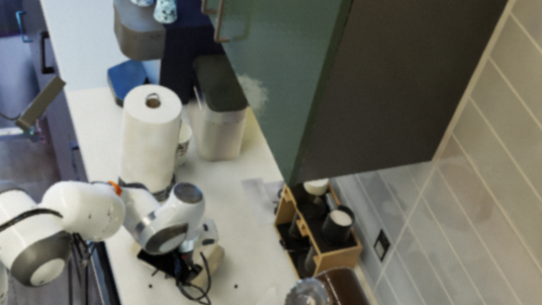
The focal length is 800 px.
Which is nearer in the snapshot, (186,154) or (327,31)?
(327,31)

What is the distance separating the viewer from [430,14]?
1.372 metres

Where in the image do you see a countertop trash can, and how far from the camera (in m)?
[209,84], 2.340 m

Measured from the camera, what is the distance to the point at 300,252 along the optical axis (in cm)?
223.8

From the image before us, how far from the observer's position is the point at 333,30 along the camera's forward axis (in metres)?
1.319

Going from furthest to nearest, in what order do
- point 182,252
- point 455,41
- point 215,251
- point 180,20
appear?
point 180,20, point 215,251, point 182,252, point 455,41

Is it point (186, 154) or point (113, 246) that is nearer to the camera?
point (113, 246)

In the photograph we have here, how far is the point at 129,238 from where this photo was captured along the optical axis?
7.186ft

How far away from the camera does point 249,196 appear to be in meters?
2.362

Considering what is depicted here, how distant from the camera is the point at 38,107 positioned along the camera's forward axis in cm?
183.0

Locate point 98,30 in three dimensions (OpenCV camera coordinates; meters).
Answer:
(-0.586, -0.412, 2.742)

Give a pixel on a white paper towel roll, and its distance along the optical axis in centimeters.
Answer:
(154, 170), 218.4 centimeters

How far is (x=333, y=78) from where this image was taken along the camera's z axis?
1.410 metres

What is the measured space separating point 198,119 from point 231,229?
1.174 feet

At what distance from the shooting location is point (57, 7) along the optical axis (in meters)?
2.786

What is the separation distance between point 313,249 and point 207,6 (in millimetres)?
679

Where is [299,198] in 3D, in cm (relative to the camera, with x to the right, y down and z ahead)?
(7.6, 12.0, 211.2)

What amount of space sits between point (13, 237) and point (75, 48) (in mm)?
1347

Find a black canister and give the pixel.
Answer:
(331, 237)

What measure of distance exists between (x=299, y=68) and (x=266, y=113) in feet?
0.713
